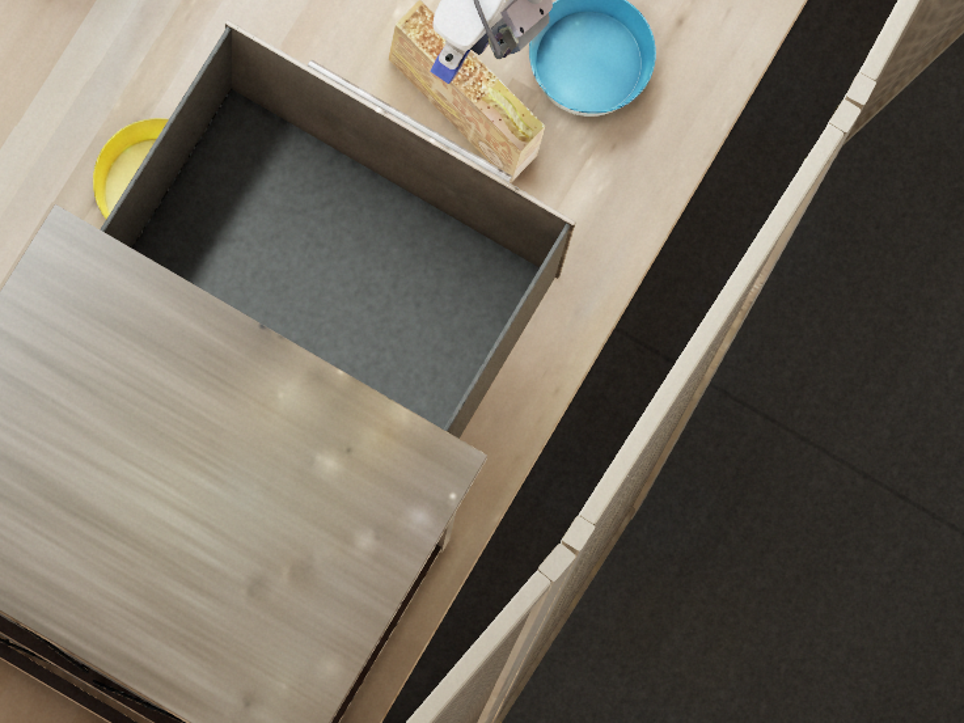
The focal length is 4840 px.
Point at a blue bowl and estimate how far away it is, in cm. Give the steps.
Pixel: (592, 39)
Opposite edges: (561, 108), (626, 0)
Size in pixels = sqrt((626 - 561)**2 + (108 - 0)**2) = 126 px
Actual size ~ 12.1 cm
Depth = focal length * actual size / size in pixels = 4840 * 12.1 / 126 = 464.8 cm
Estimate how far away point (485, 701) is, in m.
4.002
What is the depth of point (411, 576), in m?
3.874
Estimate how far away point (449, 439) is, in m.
3.905
